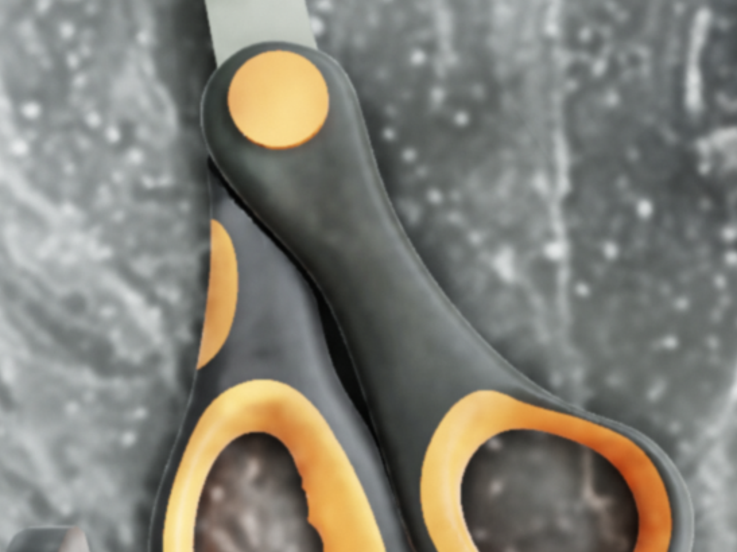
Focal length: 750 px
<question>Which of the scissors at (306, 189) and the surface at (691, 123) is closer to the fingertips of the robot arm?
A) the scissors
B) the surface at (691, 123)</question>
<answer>A</answer>
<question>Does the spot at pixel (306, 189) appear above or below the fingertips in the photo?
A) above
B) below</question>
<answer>A</answer>
